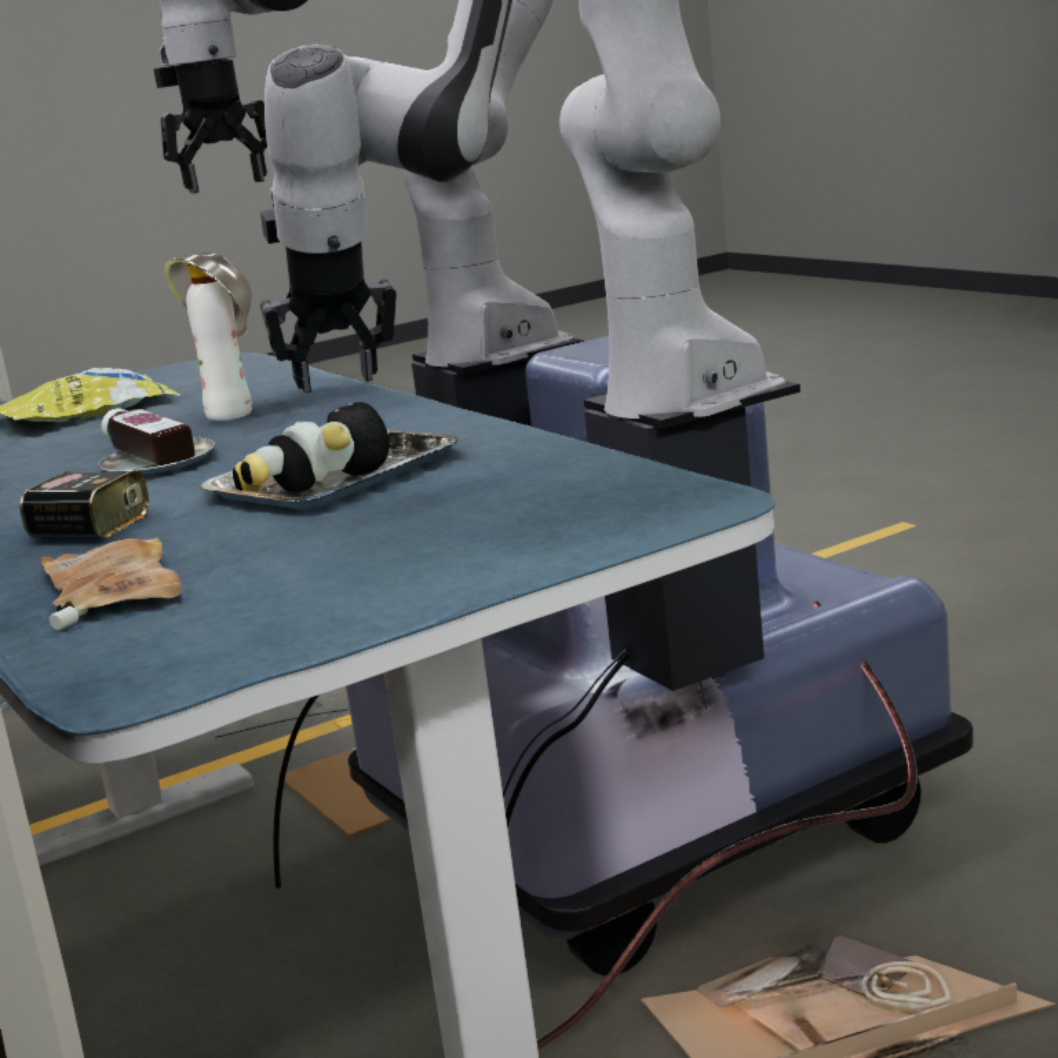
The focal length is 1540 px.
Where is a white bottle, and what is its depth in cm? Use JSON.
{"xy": [215, 350], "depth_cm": 204.1}
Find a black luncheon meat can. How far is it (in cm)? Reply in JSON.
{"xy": [69, 493], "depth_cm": 159.0}
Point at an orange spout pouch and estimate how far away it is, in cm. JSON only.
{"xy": [113, 584], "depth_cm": 139.2}
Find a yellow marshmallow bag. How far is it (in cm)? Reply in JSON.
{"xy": [81, 398], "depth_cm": 218.3}
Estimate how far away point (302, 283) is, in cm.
151.4
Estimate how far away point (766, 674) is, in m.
1.985
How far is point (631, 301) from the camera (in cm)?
177.6
